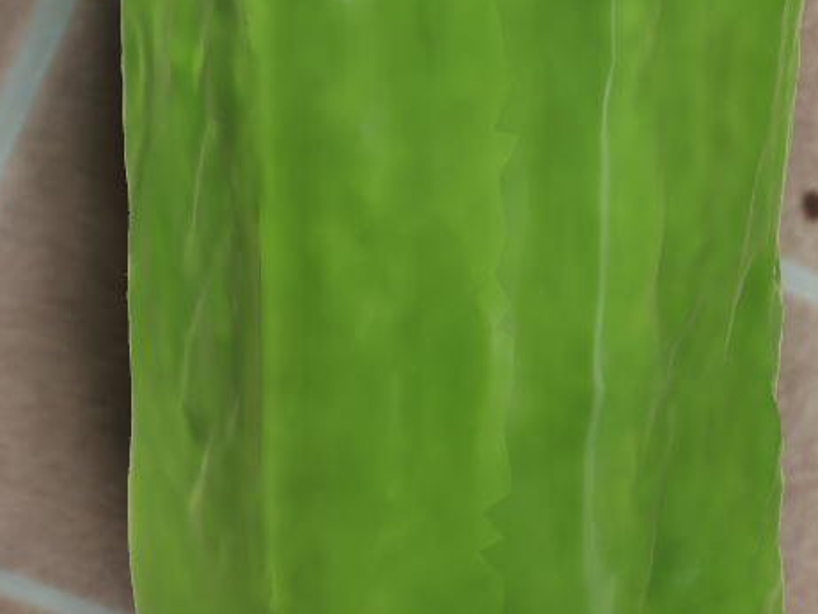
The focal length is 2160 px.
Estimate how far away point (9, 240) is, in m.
0.166
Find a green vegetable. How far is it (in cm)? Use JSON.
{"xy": [490, 180], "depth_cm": 12.9}
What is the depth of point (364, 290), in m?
0.129
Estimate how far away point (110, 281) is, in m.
0.168
